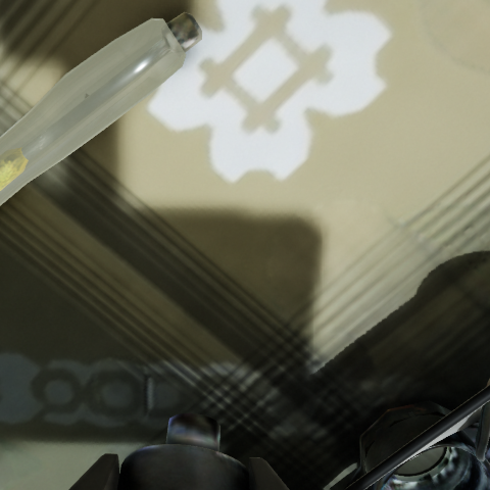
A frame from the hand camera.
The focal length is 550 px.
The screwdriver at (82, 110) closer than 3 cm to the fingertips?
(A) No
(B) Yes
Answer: A
